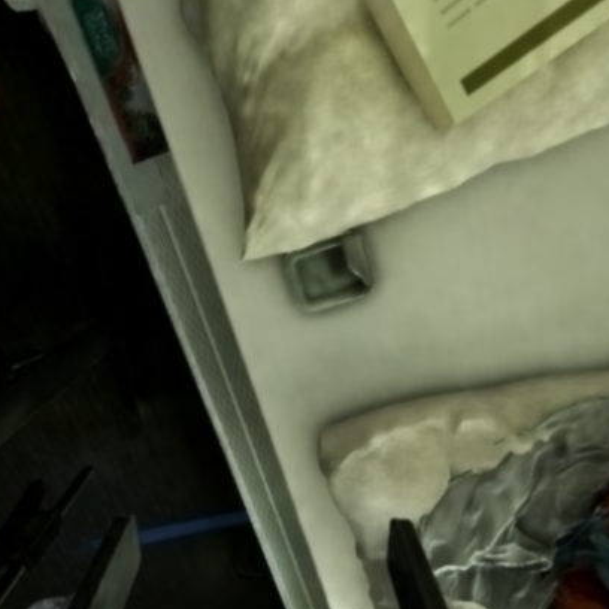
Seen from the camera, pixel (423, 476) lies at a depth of 24.1 cm.
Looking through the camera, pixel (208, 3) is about 16.8 cm away.
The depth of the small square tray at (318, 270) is 25.4 cm.
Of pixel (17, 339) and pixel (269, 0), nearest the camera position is pixel (269, 0).
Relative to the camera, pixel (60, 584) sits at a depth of 120.9 cm.
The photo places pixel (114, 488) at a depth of 113.0 cm.
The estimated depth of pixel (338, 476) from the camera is 24.2 cm.
